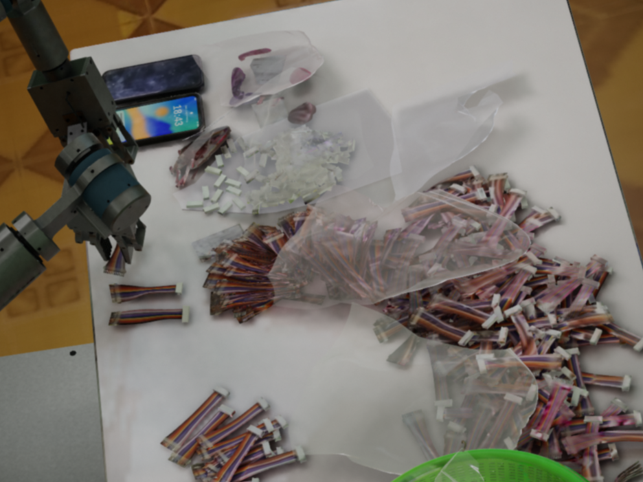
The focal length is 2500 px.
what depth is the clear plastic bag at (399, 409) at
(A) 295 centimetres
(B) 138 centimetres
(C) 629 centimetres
A
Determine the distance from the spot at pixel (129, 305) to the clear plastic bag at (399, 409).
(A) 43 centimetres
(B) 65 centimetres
A
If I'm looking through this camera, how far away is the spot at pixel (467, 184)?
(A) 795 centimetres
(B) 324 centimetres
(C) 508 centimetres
B
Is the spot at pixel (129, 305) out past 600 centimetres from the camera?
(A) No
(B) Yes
A
